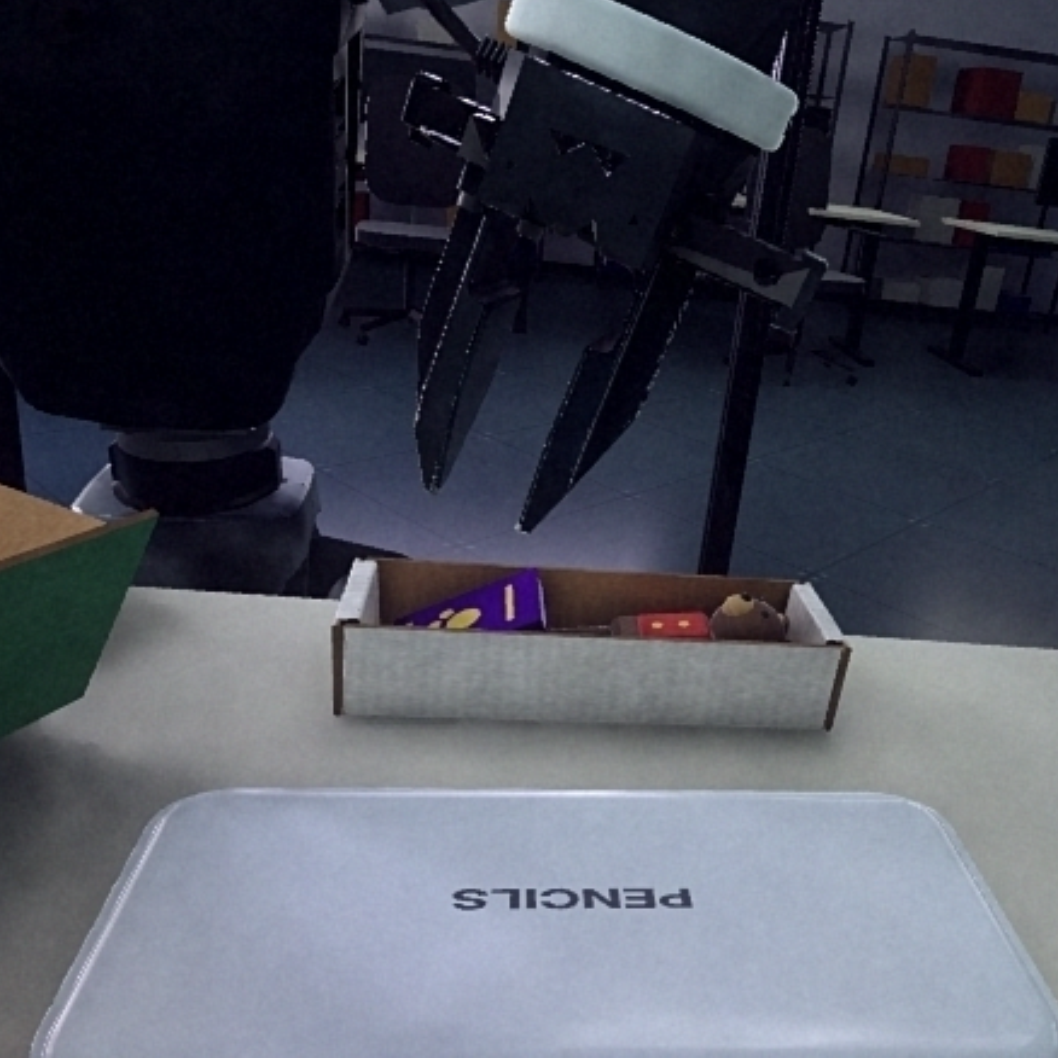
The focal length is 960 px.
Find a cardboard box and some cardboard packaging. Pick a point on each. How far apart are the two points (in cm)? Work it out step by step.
Cardboard box: at (390, 593), depth ≈ 36.5 cm
Cardboard packaging: at (8, 568), depth ≈ 21.3 cm
Gap in the image plane ≈ 5.2 cm
Depth gap = 36.5 - 21.3 = 15.2 cm
Straight-line distance = √(gap in the image plane² + depth gap²) = √(5.2² + 15.2²) = 16.1 cm
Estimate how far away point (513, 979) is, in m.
0.19
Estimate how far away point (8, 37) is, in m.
0.39
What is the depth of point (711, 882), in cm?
22.4
